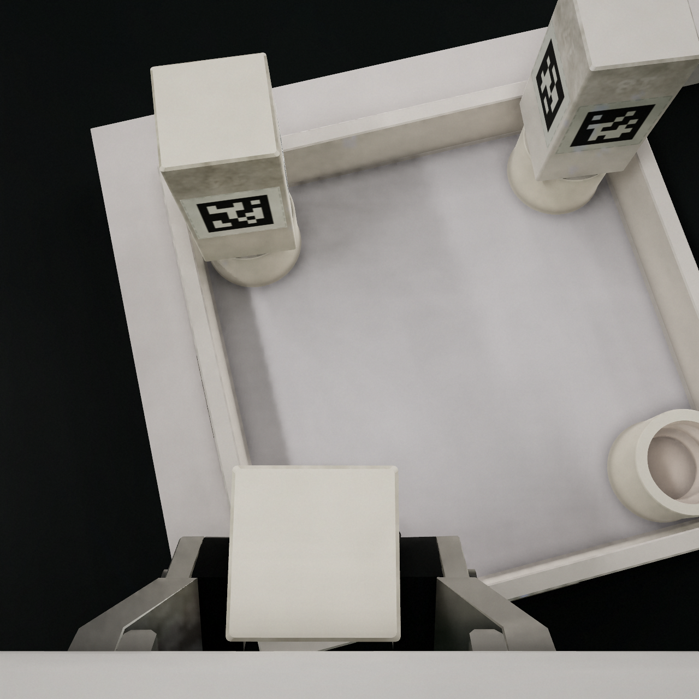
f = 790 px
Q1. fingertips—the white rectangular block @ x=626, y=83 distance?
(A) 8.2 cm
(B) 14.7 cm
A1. B

